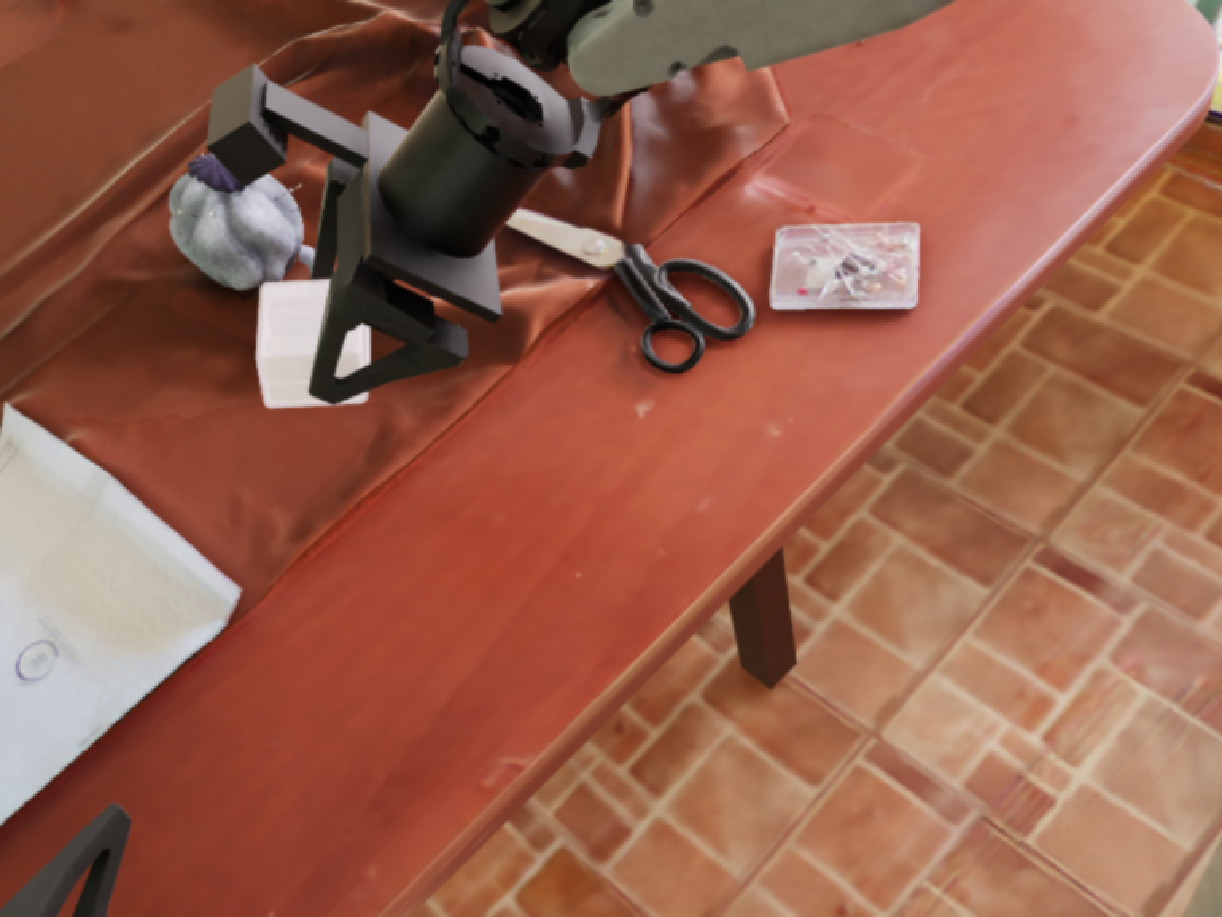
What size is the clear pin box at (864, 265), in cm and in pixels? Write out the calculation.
Physical size ~ 7.7 cm
Edge pixels: (771, 265), (917, 265)
Apparent size = 917 - 771 = 146 px
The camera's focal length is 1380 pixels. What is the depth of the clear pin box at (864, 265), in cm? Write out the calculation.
Distance from the camera = focal length * physical size / apparent size = 1380 * 7.7 / 146 = 72.8 cm
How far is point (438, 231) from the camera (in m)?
0.583
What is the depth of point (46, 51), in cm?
111.4
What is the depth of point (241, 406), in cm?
83.0
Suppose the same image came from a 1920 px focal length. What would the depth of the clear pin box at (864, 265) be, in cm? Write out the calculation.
Distance from the camera = focal length * physical size / apparent size = 1920 * 7.7 / 146 = 101.3 cm
